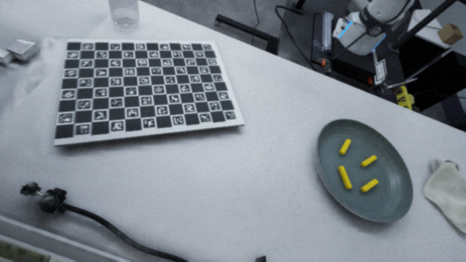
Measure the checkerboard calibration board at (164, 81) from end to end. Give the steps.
Physical span ≈ 37.8 cm
Endpoints: (60, 93), (226, 74)
Apparent span = √((226 − 60)² + (93 − 74)²) = 167 px
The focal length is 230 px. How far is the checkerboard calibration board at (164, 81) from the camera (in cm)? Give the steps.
Depth = focal length × physical span / apparent span = 230 × 37.8 / 167 = 52.1 cm
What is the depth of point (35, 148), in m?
0.425
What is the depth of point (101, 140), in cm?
43.5
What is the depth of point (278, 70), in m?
0.690
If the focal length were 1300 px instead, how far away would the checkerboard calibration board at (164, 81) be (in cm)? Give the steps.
Depth = focal length × physical span / apparent span = 1300 × 37.8 / 167 = 294.3 cm
